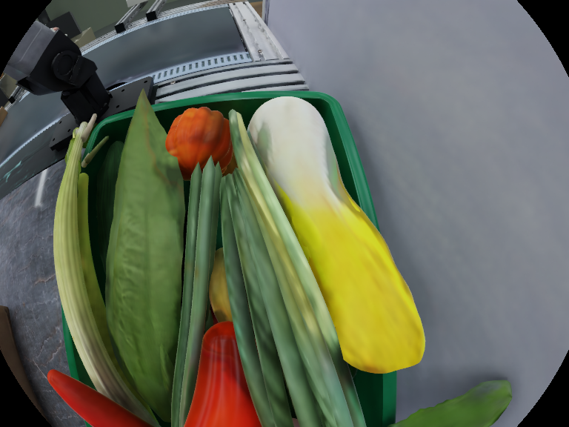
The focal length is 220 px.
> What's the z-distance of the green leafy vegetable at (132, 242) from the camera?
The green leafy vegetable at (132, 242) sits about 117 mm away.
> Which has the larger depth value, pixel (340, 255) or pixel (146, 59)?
I think pixel (146, 59).
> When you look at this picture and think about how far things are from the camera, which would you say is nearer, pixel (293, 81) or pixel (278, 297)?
Closer: pixel (278, 297)
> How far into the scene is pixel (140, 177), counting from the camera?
128 mm from the camera.
